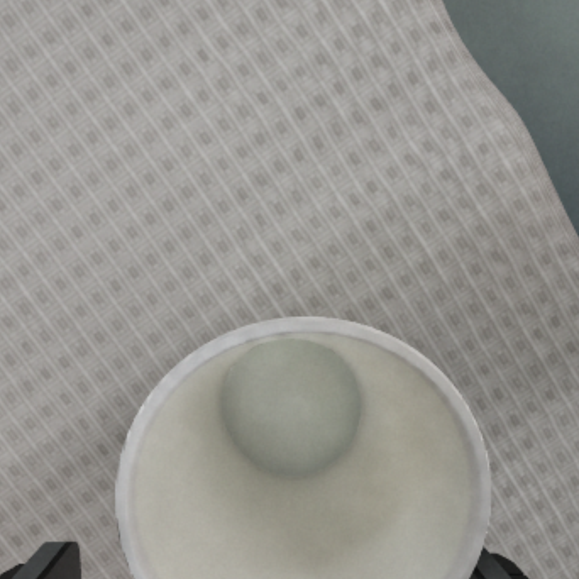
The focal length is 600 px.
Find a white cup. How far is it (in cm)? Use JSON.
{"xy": [317, 520], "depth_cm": 18.3}
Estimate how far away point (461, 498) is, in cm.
12.6
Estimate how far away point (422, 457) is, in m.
0.151
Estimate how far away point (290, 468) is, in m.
0.219
